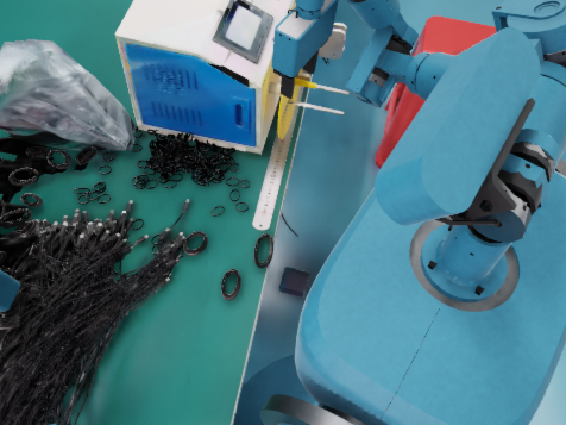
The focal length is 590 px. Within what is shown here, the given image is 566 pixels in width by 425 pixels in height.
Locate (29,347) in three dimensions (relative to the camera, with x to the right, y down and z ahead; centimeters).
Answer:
(-43.8, 23.2, 101.2)

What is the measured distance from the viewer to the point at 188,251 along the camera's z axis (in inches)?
46.70

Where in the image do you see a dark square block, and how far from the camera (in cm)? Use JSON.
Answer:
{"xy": [297, 283], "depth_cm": 194.2}

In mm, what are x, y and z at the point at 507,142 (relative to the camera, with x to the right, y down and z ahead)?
(138, -43, 361)

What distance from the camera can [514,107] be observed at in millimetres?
374

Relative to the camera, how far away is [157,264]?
1.18 m

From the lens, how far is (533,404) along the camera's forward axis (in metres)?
0.43

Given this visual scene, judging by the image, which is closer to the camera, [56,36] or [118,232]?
[118,232]

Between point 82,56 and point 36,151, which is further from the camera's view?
point 82,56

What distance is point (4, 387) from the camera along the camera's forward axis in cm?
97.9

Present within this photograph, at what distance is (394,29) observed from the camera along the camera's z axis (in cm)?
102.0

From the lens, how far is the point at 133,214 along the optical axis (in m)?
1.25

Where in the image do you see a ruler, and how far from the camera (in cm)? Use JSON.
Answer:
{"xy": [283, 147], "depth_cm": 135.4}

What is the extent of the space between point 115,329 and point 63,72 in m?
0.56

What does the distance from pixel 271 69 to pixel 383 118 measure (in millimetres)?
1251

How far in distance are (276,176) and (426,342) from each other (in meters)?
0.89

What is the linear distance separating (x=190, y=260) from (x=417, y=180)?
3.006ft

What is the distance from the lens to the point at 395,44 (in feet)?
3.44

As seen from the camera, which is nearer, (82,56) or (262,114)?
(262,114)
